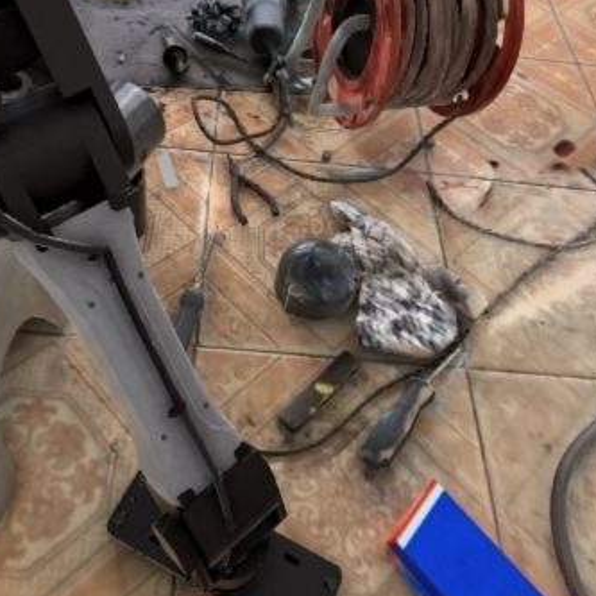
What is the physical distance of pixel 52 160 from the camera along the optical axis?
0.948ft

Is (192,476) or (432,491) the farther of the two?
(432,491)

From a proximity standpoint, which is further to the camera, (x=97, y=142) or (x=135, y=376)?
(x=135, y=376)

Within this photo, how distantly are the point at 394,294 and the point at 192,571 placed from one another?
15.21 inches

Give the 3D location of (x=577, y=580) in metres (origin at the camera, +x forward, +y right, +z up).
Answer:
(0.554, 0.248, -0.253)

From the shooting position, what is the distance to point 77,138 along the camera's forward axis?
0.969 ft

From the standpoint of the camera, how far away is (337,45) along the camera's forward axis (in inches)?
28.48

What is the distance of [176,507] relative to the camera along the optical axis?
37.0cm

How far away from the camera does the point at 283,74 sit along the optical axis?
88.6 centimetres

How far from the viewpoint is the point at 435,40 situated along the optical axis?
689 mm

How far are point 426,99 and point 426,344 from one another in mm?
324

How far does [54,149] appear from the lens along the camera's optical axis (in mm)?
288

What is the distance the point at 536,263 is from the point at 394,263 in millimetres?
200

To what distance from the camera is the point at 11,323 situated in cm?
48.9

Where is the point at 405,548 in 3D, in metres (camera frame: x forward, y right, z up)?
(0.530, 0.093, -0.222)

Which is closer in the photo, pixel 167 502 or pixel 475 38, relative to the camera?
pixel 167 502

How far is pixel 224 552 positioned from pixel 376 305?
0.34 m
